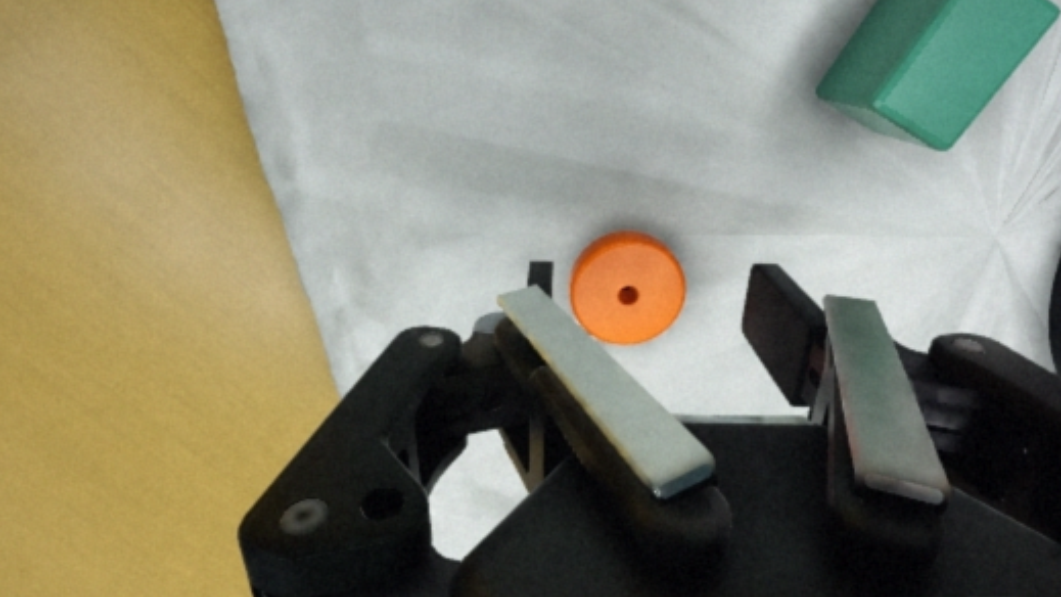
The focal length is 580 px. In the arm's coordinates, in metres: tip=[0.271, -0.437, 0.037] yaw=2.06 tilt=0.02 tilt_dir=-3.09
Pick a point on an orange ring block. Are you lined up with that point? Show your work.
Orange ring block: at (628, 309)
Going straight down, the gripper lands at: (644, 278)
Error right in the image: about -0.003 m
Error up in the image: about -0.011 m
Image right, in the arm's axes = (cos(yaw), sin(yaw)) = (cos(2.06), sin(2.06)) = (-0.470, 0.883)
Image up, in the arm's axes = (-sin(yaw), cos(yaw)) = (-0.883, -0.470)
Move = error right * image right + error up * image up = -0.003 * (-0.470, 0.883) + (-0.011) * (-0.883, -0.470) = (0.011, 0.003) m
New position = tip + move = (0.271, -0.437) + (0.011, 0.003) = (0.282, -0.434) m
Distance to move = sqrt(0.011^2 + 0.003^2) = 0.011 m
Lined up (within 0.02 m)? 0.011 < 0.02, so yes
